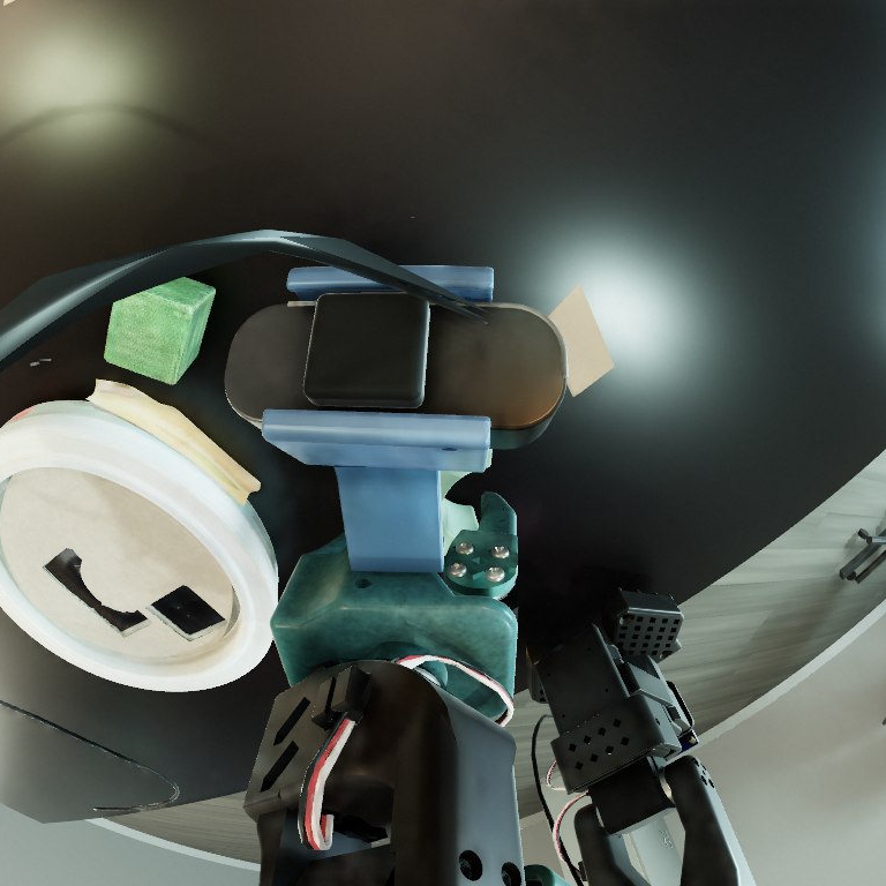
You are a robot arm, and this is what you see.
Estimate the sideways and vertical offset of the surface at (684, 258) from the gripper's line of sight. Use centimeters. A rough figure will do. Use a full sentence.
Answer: Depth aside, aligning with the surface at (684, 258) needs a move of 10cm right and 10cm up.
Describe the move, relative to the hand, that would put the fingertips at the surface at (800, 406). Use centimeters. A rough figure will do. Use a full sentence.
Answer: Expressed in the hand's own frame, the displacement to the surface at (800, 406) is 21cm right, 3cm up and 5cm forward.
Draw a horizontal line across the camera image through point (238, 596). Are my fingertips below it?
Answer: No.
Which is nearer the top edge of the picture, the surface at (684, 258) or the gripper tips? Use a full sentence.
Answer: The surface at (684, 258) is closer to the top edge than the gripper tips.
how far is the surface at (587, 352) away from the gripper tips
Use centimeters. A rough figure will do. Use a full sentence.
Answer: The straight-line distance between the gripper tips and the surface at (587, 352) is 9cm.
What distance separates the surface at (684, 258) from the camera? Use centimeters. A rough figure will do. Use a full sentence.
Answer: The surface at (684, 258) sits 19cm from the camera.
